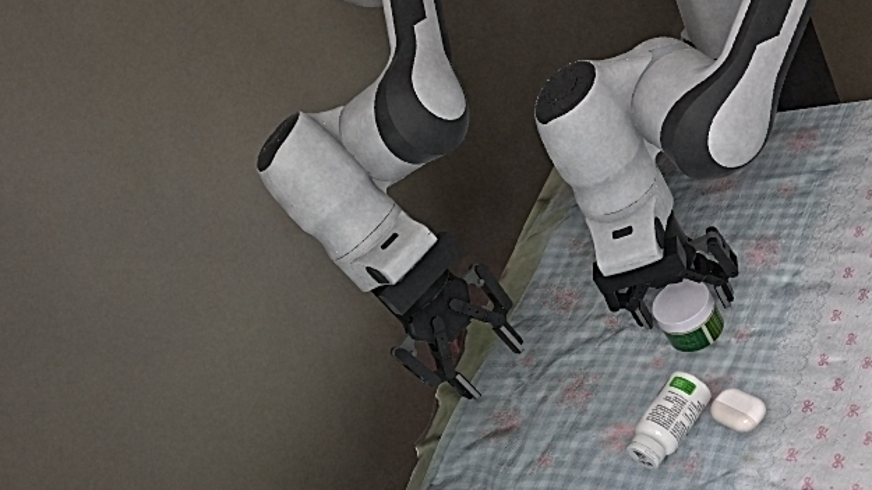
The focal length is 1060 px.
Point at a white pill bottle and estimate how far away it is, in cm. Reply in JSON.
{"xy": [667, 422], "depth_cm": 111.1}
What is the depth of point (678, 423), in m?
1.11
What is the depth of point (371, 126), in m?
1.04
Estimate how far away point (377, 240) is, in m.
1.05
